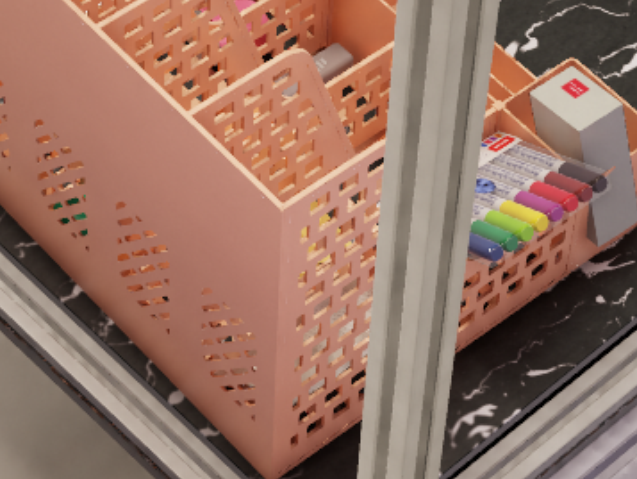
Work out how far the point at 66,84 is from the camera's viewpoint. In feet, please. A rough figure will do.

5 feet

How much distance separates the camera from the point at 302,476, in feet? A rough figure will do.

5 feet

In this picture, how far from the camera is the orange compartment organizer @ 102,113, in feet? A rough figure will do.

5 feet

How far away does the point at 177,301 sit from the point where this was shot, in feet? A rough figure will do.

5 feet

